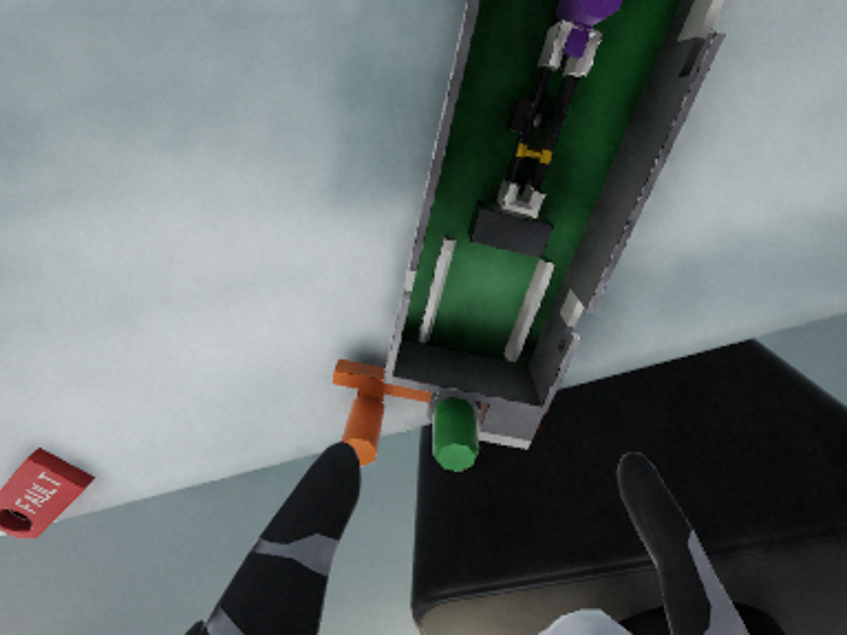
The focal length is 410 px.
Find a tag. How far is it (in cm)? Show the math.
Pixel: (51, 486)
Opposite edges: (13, 471), (57, 515)
Size in pixels = √((57 - 13)² + (515 - 471)²) = 62 px
Actual size ≈ 3.6 cm
Depth = focal length × actual size / size in pixels = 410 × 3.6 / 62 = 23.8 cm
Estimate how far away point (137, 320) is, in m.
0.185
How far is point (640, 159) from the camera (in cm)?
13.1
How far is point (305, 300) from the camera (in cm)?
18.0
